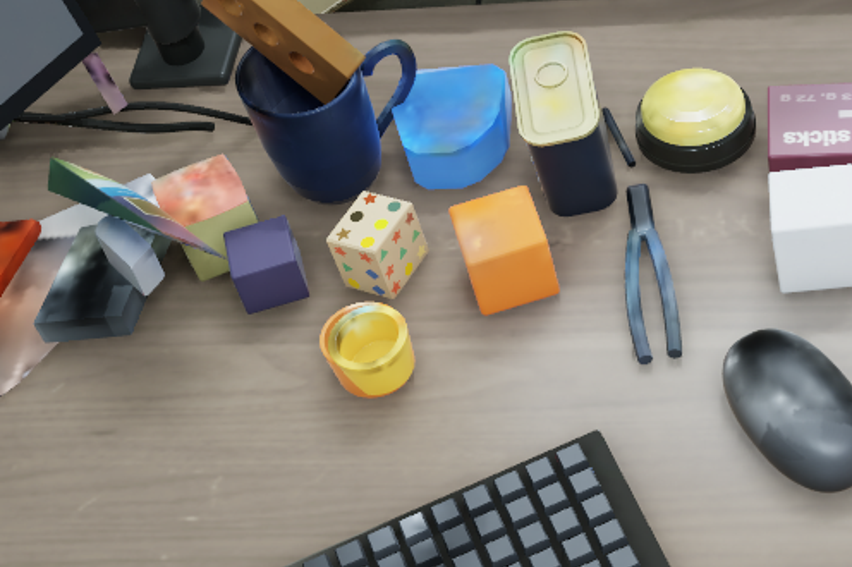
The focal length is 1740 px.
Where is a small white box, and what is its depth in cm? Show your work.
Location: (820, 263)
Edge pixels: (809, 168), (821, 290)
Size in pixels = √((821 - 809)² + (290 - 168)²) = 123 px
Real size ≈ 7.8 cm
Depth = focal length · real size / size in pixels = 1740 · 7.8 / 123 = 110.3 cm
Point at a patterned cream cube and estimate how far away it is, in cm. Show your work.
Location: (389, 234)
Edge pixels: (342, 218), (413, 269)
Size in pixels = √((413 - 342)² + (269 - 218)²) = 87 px
Real size ≈ 6.1 cm
Depth = focal length · real size / size in pixels = 1740 · 6.1 / 87 = 122.0 cm
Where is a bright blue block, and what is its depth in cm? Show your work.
Location: (478, 119)
Edge pixels: (398, 132), (510, 123)
Size in pixels = √((510 - 398)² + (132 - 123)²) = 112 px
Real size ≈ 7.9 cm
Depth = focal length · real size / size in pixels = 1740 · 7.9 / 112 = 122.7 cm
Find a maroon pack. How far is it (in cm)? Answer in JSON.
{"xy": [815, 138], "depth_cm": 115.0}
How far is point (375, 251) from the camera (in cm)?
113.1
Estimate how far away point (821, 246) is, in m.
1.085
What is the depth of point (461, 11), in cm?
134.2
